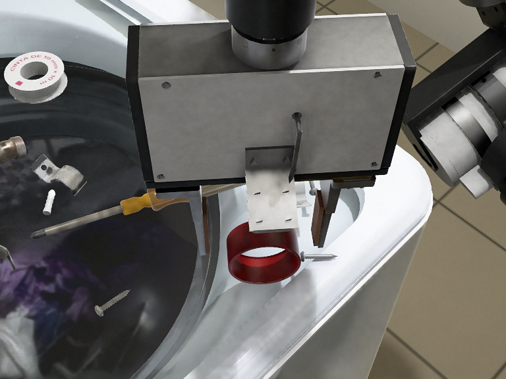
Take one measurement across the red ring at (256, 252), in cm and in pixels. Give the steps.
True size ~ 5.1 cm
Endpoints: (227, 252), (299, 252)
Size in pixels = 299 - 227 = 72 px
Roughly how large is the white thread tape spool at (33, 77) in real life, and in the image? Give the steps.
True size ~ 5.0 cm
Endpoints: (8, 84), (63, 70)
Size in pixels = sqrt((63 - 8)**2 + (84 - 70)**2) = 57 px
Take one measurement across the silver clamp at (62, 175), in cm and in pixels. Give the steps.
True size ~ 4.5 cm
Endpoints: (33, 162), (83, 186)
Size in pixels = sqrt((83 - 33)**2 + (186 - 162)**2) = 55 px
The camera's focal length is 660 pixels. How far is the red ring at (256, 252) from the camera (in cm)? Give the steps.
Distance = focal length * true size / size in pixels = 660 * 5.1 / 72 = 46.7 cm
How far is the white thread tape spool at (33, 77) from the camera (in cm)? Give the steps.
Distance = focal length * true size / size in pixels = 660 * 5.0 / 57 = 57.9 cm
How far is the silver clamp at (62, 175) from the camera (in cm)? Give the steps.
Distance = focal length * true size / size in pixels = 660 * 4.5 / 55 = 54.0 cm
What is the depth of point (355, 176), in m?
0.387
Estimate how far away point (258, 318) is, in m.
0.476
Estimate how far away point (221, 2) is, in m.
2.152
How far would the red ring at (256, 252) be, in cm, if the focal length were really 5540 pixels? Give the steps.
Distance = focal length * true size / size in pixels = 5540 * 5.1 / 72 = 392.4 cm
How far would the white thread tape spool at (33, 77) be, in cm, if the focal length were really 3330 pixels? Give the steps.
Distance = focal length * true size / size in pixels = 3330 * 5.0 / 57 = 292.1 cm
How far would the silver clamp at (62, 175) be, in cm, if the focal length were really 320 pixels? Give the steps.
Distance = focal length * true size / size in pixels = 320 * 4.5 / 55 = 26.2 cm
